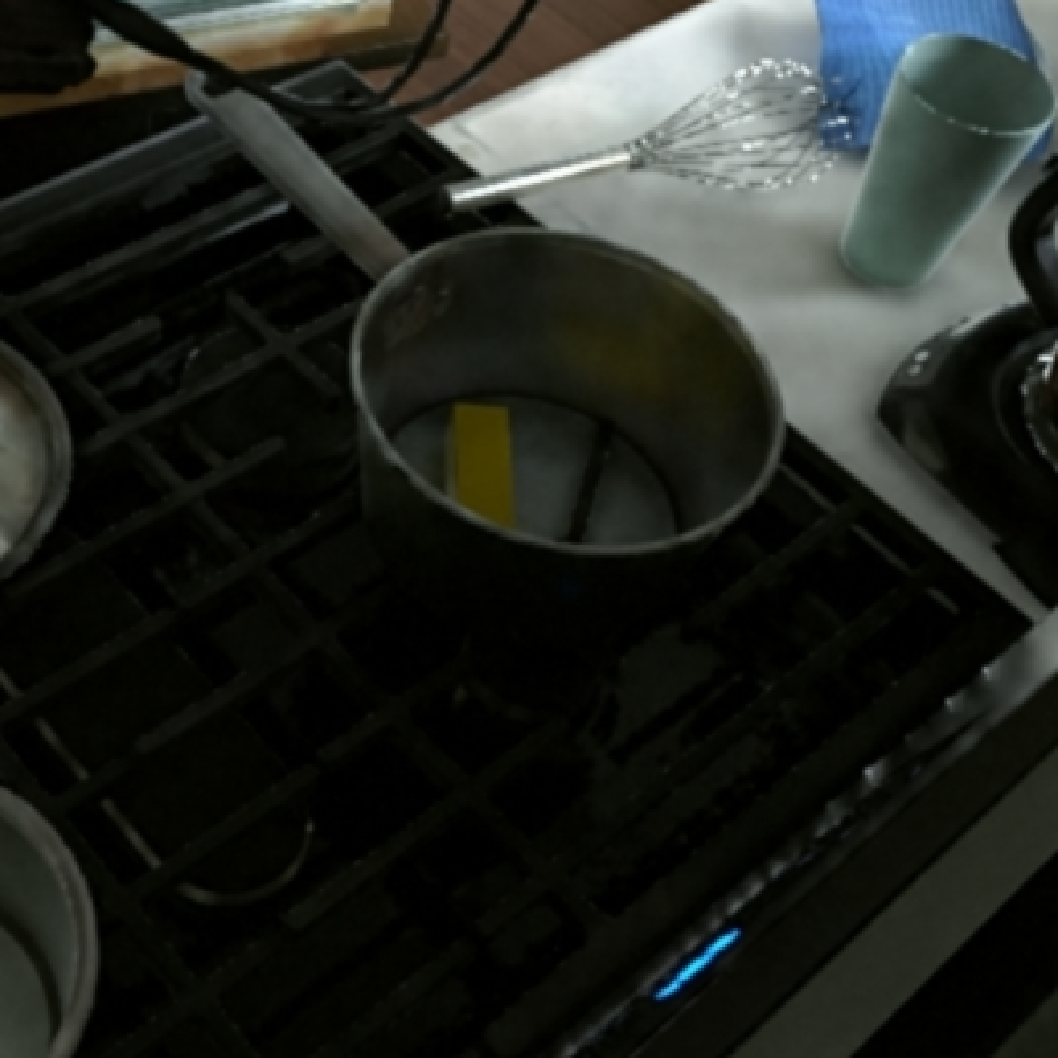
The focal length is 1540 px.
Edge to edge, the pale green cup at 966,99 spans 7.5 cm.
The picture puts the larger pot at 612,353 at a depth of 76.5 cm.
